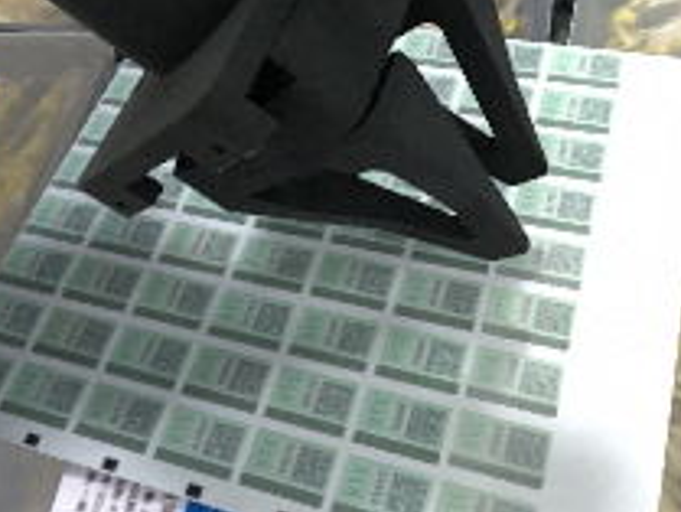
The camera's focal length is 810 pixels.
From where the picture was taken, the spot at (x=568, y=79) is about 0.27 m away.
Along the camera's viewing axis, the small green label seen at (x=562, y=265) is 0.24 m out.
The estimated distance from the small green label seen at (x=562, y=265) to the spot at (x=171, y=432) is 0.12 m.
